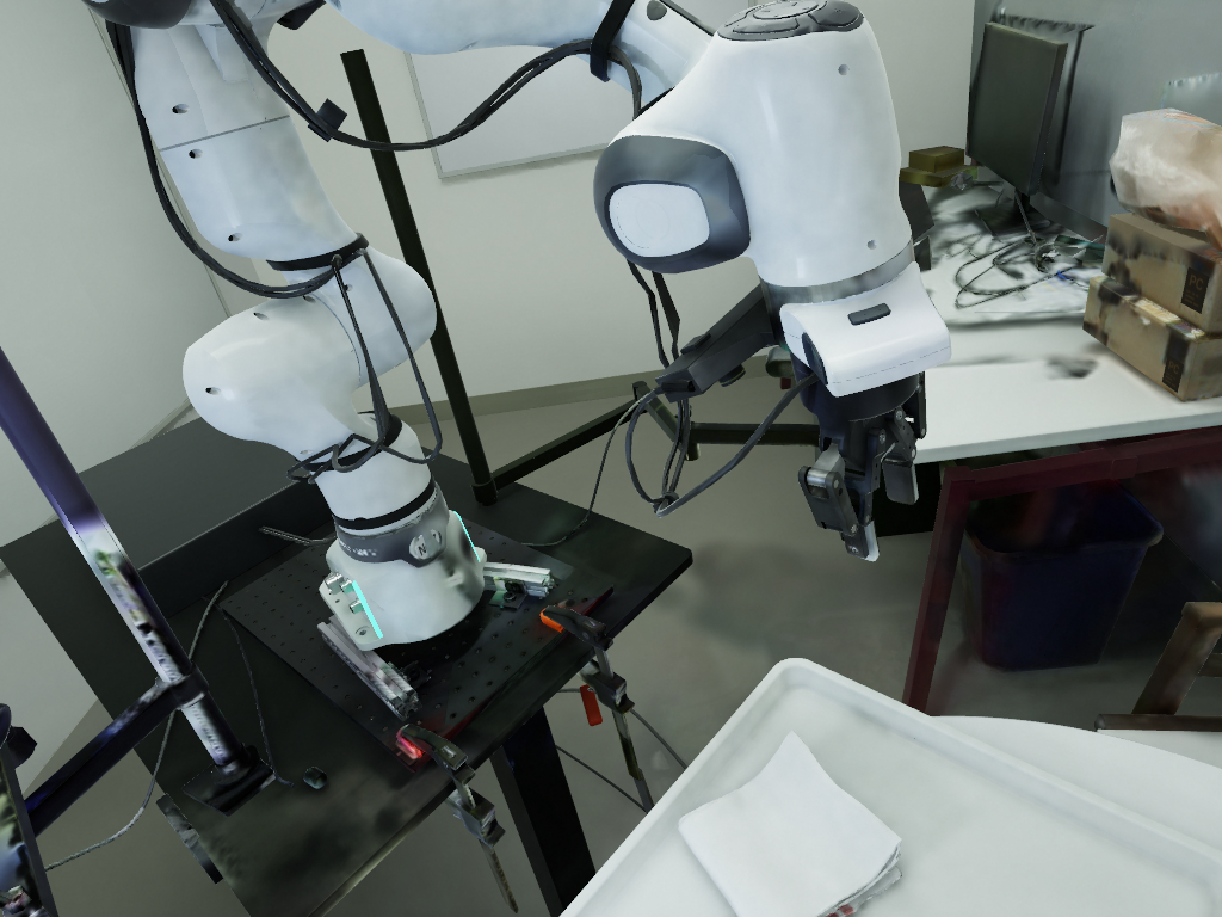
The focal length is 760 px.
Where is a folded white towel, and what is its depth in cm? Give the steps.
Pixel: (759, 839)
Edge pixels: (726, 898), (854, 798)
Span in the image = sqrt((854 - 726)^2 + (898 - 798)^2) = 162 px
Physical span ≈ 15.0 cm
Depth = focal length * physical span / span in the image = 760 * 15.0 / 162 = 70.4 cm
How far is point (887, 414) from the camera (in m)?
0.51
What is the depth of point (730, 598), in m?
2.12
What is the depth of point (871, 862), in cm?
68.5
